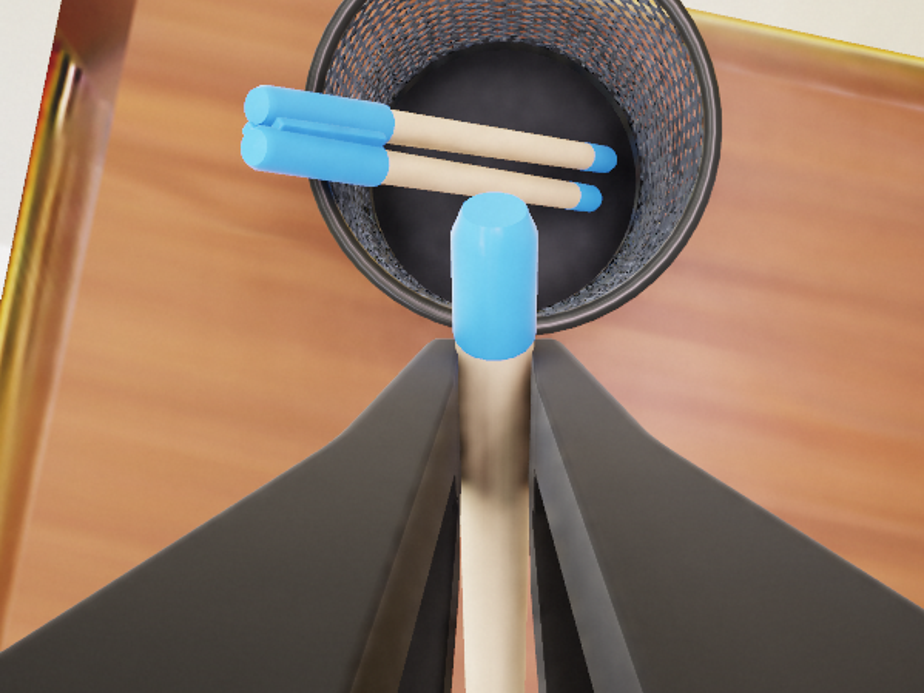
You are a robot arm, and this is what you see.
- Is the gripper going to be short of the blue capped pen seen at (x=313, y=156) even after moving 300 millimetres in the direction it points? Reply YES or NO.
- NO
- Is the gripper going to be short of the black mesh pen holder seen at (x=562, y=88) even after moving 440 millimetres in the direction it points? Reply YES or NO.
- NO
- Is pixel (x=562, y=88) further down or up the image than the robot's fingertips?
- up
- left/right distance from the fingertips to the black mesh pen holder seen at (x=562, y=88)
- right by 21 millimetres
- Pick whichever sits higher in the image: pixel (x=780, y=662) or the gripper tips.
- the gripper tips
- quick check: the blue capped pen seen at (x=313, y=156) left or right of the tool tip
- left
